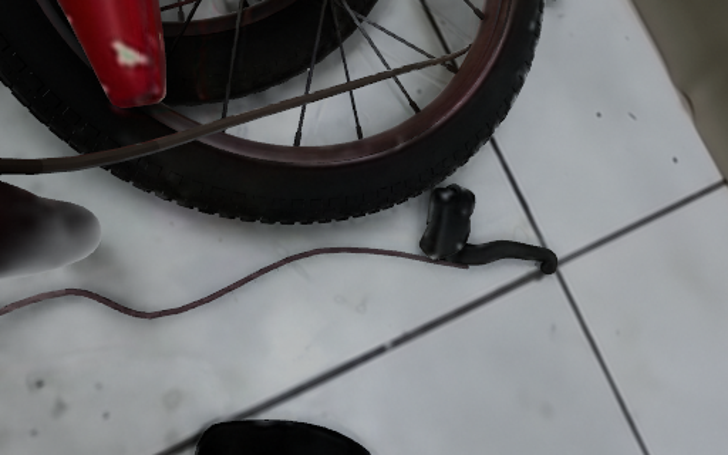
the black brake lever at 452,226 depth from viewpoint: 14 inches
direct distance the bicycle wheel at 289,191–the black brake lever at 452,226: 5 inches
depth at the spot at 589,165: 18 inches
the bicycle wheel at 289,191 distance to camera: 12 inches
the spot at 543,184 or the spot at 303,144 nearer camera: the spot at 303,144
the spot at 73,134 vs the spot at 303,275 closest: the spot at 73,134
